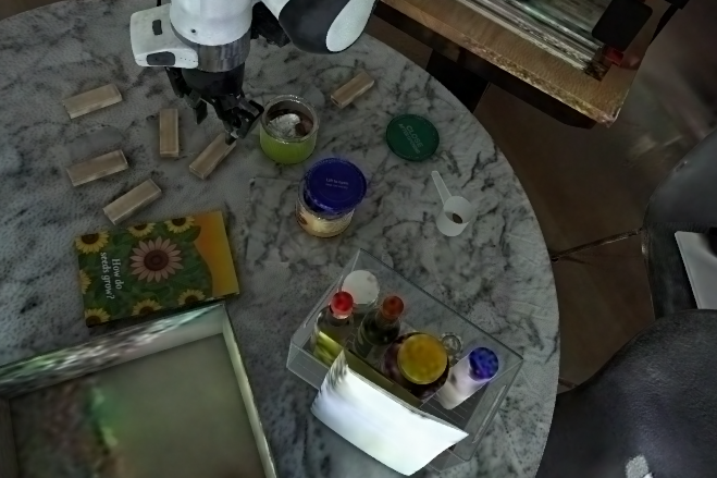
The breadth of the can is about 8.1 centimeters.
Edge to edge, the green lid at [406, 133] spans 8.8 centimeters.
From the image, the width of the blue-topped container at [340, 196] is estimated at 8.6 centimeters.
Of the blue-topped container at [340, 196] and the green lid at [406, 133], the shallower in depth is the blue-topped container.
